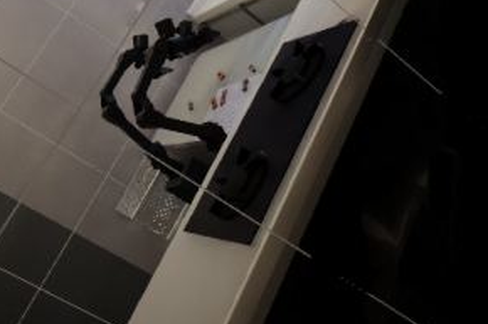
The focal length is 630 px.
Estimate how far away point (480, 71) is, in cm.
189.2
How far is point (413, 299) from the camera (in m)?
2.179
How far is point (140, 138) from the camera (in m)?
2.581
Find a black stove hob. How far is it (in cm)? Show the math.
Location: (286, 76)
Edges: (216, 238), (320, 30)
Size in the image = sqrt((320 - 216)**2 + (238 - 30)**2) = 233 px
Actual size ~ 71.9 cm
Depth = focal length * actual size / size in the image = 630 * 71.9 / 233 = 194.4 cm
